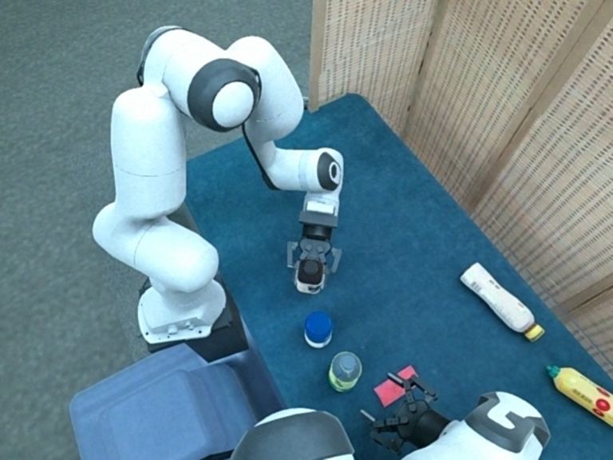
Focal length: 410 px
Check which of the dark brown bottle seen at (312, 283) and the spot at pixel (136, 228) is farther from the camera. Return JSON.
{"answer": "dark brown bottle seen at (312, 283)"}
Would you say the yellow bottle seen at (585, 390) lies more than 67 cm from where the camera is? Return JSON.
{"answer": true}
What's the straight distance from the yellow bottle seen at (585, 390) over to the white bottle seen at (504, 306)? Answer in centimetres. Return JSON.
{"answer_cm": 23.9}
